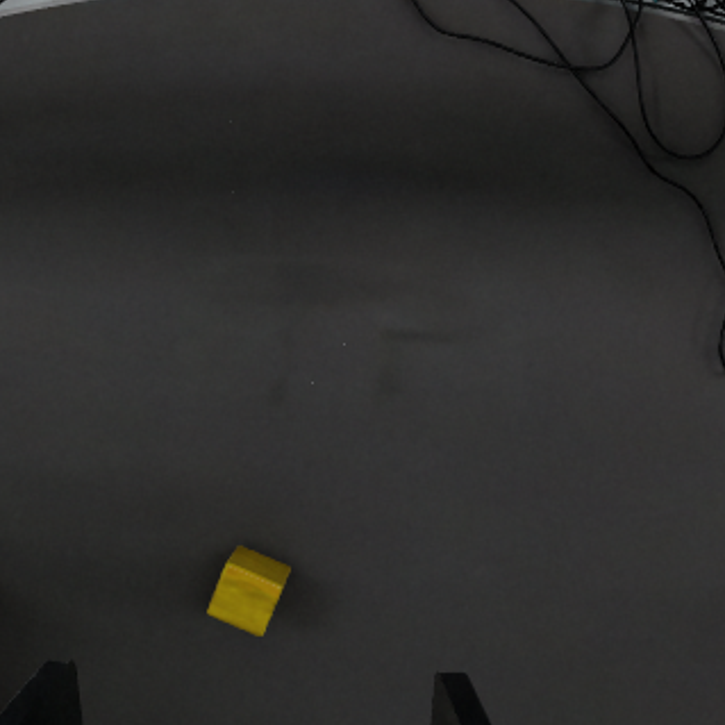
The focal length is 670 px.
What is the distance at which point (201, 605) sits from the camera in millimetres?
548

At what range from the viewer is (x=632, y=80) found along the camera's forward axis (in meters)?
0.524

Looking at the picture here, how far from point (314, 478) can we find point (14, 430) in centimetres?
28.1

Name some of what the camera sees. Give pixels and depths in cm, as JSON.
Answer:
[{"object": "yellow block", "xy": [244, 607], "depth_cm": 49.5}]

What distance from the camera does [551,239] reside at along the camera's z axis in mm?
531

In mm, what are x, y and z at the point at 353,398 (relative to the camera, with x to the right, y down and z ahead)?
(-7, 29, 539)

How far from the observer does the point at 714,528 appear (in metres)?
0.533

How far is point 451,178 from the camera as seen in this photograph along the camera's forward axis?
53.2cm

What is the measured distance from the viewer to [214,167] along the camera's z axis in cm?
53.7

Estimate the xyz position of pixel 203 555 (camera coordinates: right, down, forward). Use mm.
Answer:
(-137, 167, 546)

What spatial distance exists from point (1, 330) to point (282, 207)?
0.280 metres

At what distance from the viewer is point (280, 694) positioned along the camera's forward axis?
1.798 ft

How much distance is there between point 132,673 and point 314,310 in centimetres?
37.8

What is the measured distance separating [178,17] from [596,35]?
0.368 m

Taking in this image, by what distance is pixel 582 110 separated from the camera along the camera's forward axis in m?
0.527
